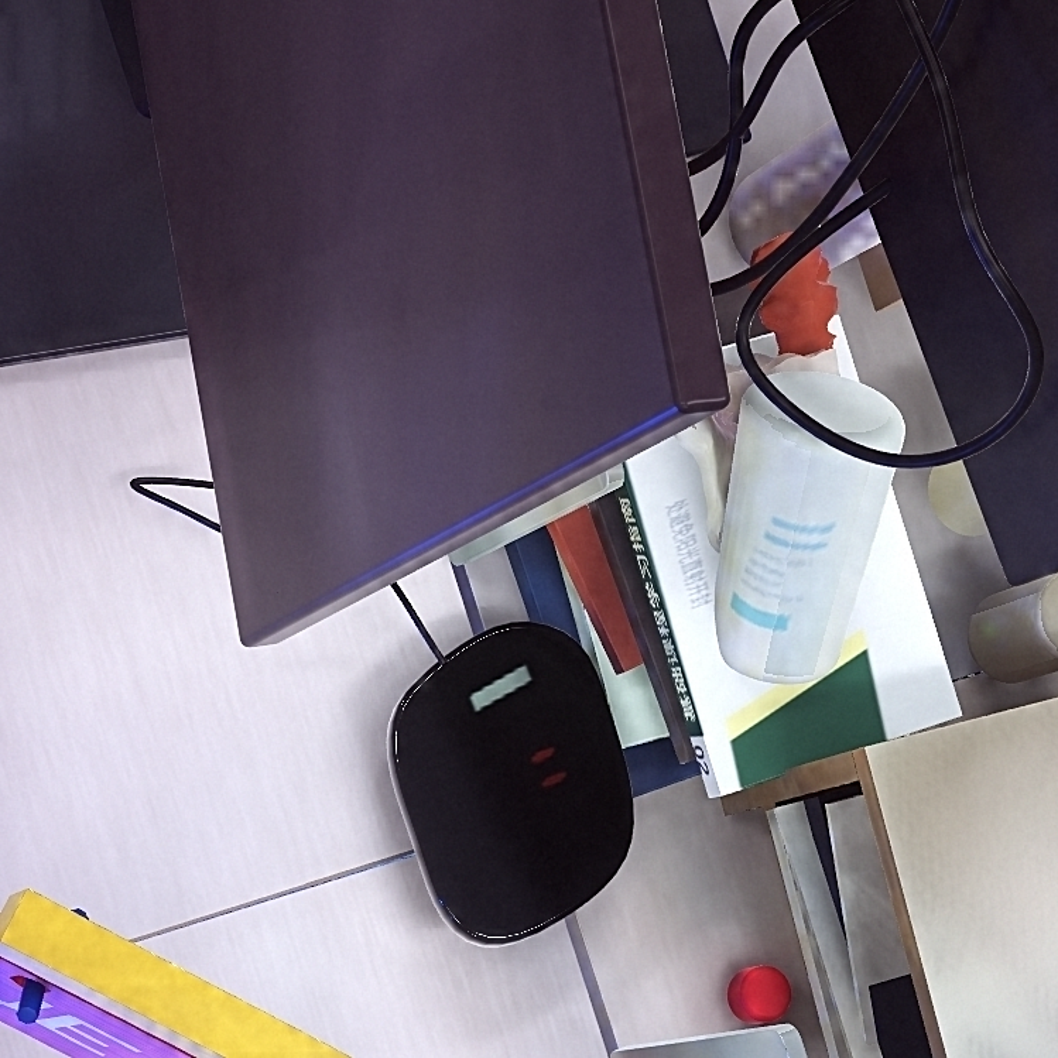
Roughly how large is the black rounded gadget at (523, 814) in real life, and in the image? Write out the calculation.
Physical span ≈ 11.1 cm
Edge pixels: (465, 641), (559, 920)
Span in pixels = sqrt((559 - 465)^2 + (920 - 641)^2) = 294 px
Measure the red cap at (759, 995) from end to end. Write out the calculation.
Physical span ≈ 2.4 cm
Edge pixels: (727, 995), (790, 995)
Span in pixels = 790 - 727 = 63 px
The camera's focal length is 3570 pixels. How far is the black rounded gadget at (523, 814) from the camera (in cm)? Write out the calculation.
Depth = focal length * physical span / span in pixels = 3570 * 11.1 / 294 = 134.8 cm
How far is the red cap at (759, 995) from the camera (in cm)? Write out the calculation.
Depth = focal length * physical span / span in pixels = 3570 * 2.4 / 63 = 136.0 cm
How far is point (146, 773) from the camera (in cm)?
131.8
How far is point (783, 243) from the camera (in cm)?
130.4
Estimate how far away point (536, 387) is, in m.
0.85
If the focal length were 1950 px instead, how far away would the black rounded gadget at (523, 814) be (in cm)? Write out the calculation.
Depth = focal length * physical span / span in pixels = 1950 * 11.1 / 294 = 73.6 cm
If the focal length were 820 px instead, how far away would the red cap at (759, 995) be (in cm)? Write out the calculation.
Depth = focal length * physical span / span in pixels = 820 * 2.4 / 63 = 31.2 cm
